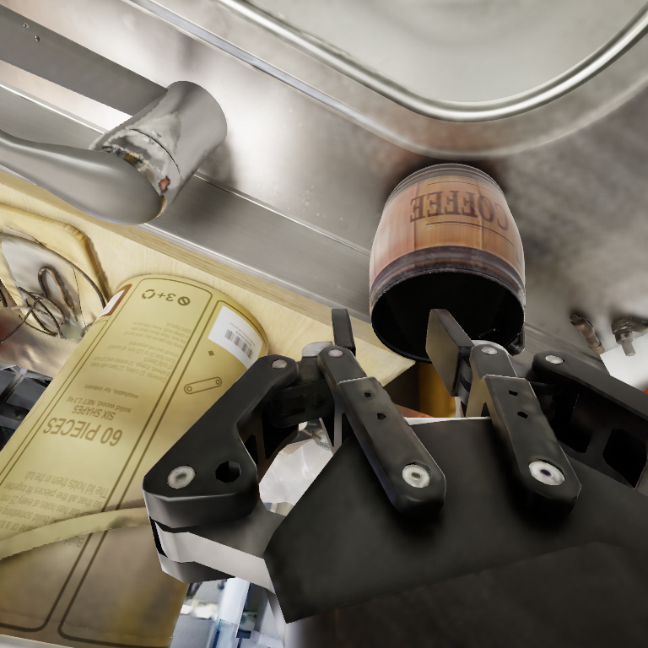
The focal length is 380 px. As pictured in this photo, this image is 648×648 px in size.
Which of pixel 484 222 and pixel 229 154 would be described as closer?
pixel 484 222

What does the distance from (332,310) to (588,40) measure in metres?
0.210

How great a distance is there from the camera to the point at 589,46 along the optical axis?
205mm

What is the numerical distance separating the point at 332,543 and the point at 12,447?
12.36 inches

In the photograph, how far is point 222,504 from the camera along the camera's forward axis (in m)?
0.076

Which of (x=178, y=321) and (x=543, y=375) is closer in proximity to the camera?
(x=543, y=375)

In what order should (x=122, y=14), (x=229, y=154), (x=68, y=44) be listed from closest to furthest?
(x=68, y=44)
(x=122, y=14)
(x=229, y=154)

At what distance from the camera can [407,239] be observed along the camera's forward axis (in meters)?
0.211

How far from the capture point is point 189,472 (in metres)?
0.079

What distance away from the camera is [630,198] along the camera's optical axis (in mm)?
253

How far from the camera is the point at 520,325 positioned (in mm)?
216

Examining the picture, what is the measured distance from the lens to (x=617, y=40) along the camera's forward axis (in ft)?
0.629

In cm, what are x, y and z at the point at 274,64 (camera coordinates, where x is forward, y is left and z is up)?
(22.3, 2.9, 15.2)

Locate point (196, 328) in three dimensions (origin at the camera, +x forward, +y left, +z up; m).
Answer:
(0.348, 0.117, -0.004)

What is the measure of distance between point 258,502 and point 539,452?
0.060m

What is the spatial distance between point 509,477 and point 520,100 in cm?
22.6

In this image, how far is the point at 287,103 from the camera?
0.242m

